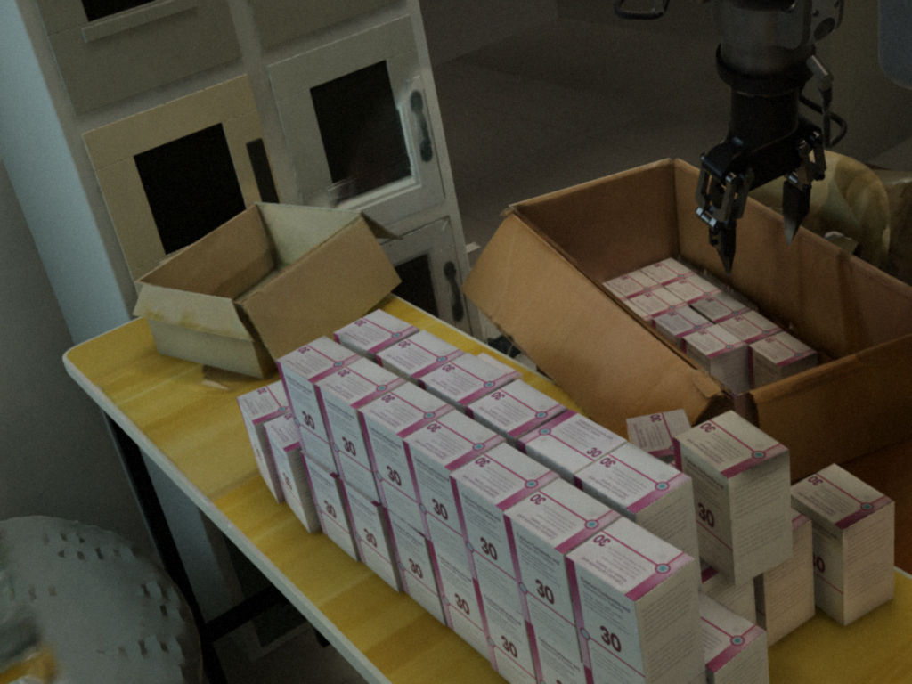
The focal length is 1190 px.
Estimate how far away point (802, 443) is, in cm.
109.0
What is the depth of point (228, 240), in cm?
153.6
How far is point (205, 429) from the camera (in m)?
1.301
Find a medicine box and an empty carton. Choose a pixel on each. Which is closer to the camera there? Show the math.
Medicine box: pixel (746, 505), depth ≈ 79.2 cm
Empty carton: pixel (288, 289), depth ≈ 137.5 cm
Comparison: 79.2 < 137.5
Closer to the camera: medicine box
